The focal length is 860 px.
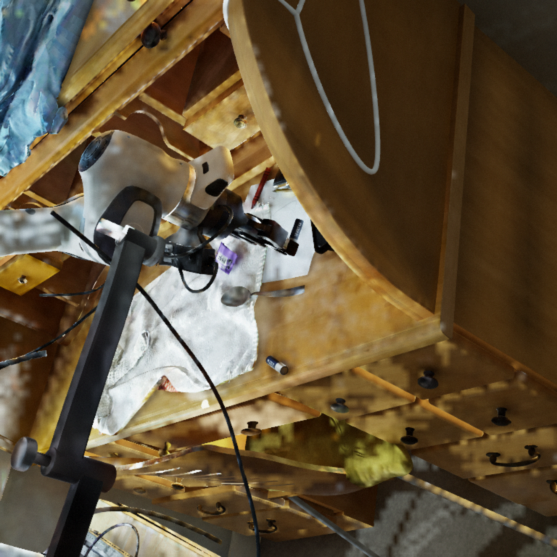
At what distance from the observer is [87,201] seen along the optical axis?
3.738ft

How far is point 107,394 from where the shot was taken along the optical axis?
5.489 ft

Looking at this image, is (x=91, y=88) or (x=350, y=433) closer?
(x=91, y=88)

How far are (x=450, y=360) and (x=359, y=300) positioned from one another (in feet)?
0.498

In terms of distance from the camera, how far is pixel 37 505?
203.0 centimetres

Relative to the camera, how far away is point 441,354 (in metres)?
1.129

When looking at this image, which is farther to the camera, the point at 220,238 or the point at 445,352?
the point at 220,238

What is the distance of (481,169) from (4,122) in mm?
736

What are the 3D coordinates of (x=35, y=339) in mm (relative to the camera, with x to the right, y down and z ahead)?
(-577, 144, 2037)

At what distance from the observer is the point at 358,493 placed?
81.72 inches

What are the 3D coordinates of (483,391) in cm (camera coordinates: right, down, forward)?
(29.0, 16.0, 121.2)

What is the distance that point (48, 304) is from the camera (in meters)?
2.069

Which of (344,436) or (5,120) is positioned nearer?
(5,120)

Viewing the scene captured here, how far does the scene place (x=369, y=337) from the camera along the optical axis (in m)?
1.145

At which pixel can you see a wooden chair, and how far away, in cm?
(298,476), 150.6 cm

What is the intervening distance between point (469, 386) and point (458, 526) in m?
0.793

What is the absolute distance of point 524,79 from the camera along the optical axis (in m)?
1.399

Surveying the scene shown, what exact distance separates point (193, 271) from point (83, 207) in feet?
0.574
